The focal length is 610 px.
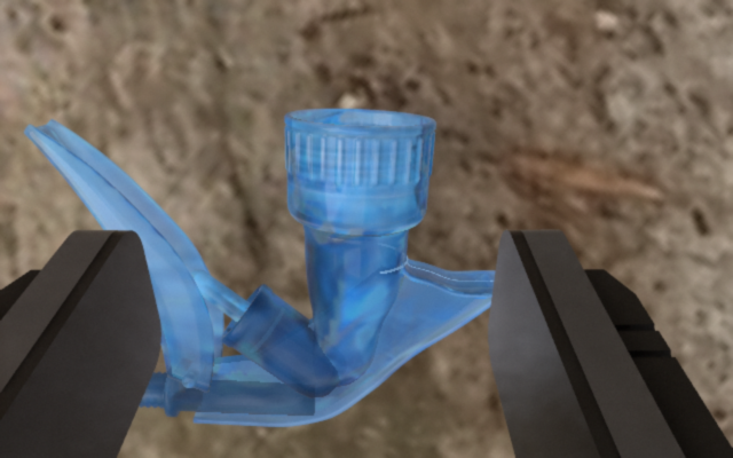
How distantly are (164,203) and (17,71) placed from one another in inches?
1.70

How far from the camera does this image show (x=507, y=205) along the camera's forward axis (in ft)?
0.461

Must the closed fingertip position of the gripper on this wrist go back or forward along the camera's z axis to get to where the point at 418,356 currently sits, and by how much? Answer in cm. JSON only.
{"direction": "forward", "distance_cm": 6.2}

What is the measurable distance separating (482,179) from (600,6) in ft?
0.154

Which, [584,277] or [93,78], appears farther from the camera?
[93,78]

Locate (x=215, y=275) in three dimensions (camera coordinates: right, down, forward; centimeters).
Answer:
(-3.5, 1.1, 14.0)

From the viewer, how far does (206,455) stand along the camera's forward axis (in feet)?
0.471

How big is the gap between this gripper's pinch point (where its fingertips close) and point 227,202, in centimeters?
6.6

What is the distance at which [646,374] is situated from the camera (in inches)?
2.37

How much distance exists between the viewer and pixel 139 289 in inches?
3.14

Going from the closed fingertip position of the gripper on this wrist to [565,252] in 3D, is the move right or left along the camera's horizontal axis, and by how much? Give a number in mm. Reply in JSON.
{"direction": "right", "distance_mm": 29}

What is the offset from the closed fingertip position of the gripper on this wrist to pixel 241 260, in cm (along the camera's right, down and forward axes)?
(-2.3, -0.3, 6.0)

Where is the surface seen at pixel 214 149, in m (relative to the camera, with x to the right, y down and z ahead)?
(-0.034, -0.018, 0.138)

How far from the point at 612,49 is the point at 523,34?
0.067 feet

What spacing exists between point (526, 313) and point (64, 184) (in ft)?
0.370

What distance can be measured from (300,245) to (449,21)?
0.061m

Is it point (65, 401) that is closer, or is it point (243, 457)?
point (65, 401)

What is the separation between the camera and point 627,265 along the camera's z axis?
142 millimetres

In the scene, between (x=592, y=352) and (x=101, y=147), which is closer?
(x=592, y=352)

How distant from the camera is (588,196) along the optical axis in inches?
5.54

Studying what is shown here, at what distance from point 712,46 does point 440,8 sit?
0.206ft

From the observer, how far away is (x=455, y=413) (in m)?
0.144

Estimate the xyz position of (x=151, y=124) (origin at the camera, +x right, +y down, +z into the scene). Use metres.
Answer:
(-0.048, -0.024, 0.137)

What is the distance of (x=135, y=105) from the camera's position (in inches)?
5.39

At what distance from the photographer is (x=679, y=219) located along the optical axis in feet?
0.465
